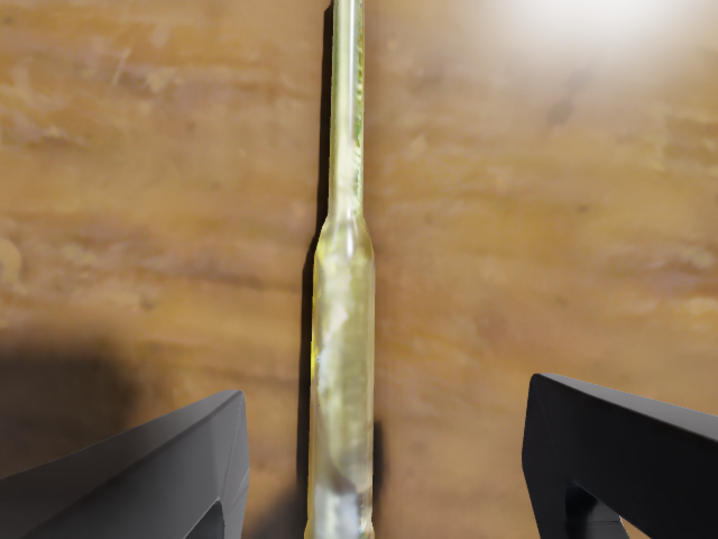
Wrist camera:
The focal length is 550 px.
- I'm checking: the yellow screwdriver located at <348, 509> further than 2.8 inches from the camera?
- Yes.
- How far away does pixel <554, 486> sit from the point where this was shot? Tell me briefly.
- Approximately 2.5 inches.
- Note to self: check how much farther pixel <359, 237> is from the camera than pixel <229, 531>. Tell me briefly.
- Depth difference is 1.6 inches.
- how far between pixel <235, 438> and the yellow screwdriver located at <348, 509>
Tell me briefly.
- approx 1.9 inches
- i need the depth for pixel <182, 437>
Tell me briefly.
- Looks like 1.9 inches.
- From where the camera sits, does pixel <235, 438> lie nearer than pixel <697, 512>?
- No.
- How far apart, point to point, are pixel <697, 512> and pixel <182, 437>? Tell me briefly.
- The distance is about 1.6 inches.
